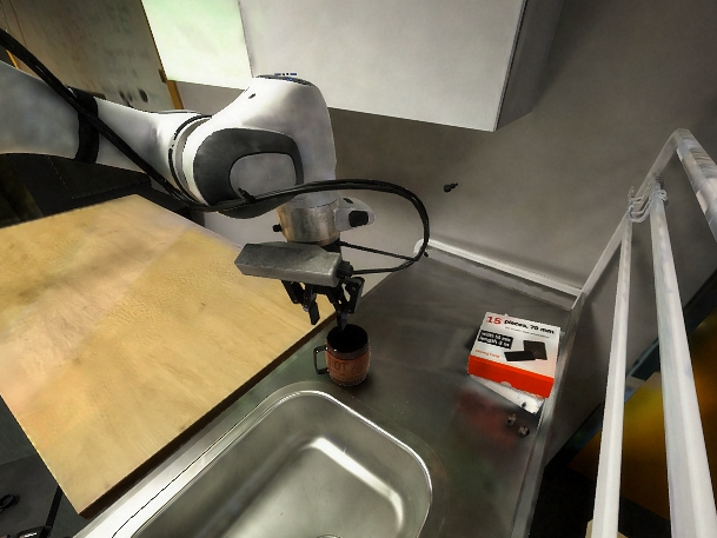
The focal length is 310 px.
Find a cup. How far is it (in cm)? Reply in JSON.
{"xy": [351, 345], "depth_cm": 71.7}
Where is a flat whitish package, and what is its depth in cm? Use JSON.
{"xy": [533, 404], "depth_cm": 63.5}
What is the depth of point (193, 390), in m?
0.635
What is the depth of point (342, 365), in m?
0.622
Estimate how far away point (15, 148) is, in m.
0.261
